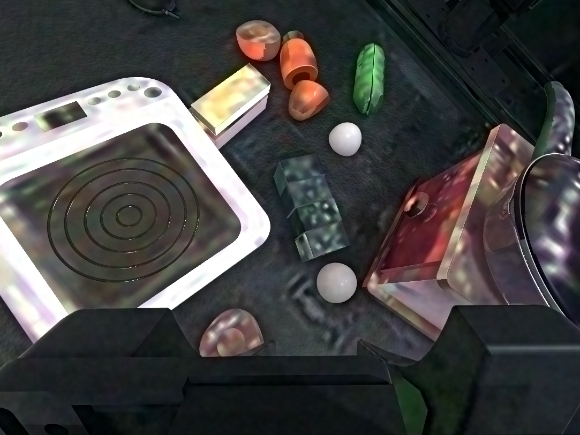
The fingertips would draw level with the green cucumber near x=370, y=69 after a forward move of 23.1 centimeters.
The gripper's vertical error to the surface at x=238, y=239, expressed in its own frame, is 3.0 centimeters up.
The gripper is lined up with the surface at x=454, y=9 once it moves 18.5 centimeters to the right and 23.4 centimeters up.
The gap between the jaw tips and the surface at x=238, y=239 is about 9.6 centimeters.
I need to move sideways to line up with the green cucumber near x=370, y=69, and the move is 6.1 centimeters to the right.
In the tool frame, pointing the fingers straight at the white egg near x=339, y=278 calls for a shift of 2.0 centimeters to the right and 1.2 centimeters down.
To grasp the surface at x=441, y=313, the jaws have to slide right.
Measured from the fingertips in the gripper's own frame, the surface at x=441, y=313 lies 10.3 centimeters to the right, 3.4 centimeters down and 5.9 centimeters forward.
